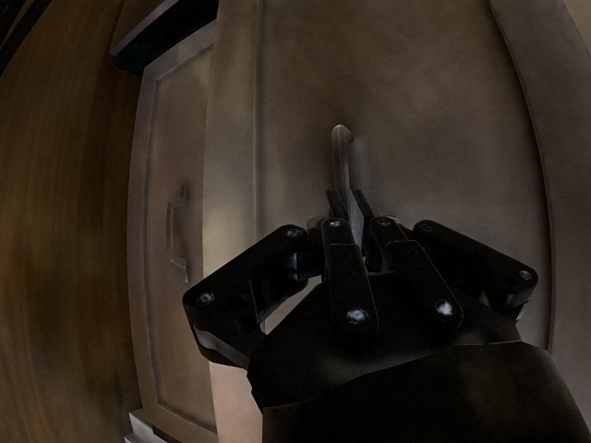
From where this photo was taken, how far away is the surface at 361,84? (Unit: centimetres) 18.6
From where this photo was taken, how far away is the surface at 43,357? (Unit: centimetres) 38.4
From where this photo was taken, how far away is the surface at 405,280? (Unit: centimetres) 9.0
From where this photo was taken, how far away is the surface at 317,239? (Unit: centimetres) 12.7
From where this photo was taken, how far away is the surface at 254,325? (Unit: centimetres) 8.7
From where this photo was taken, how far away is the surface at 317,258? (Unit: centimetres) 12.5
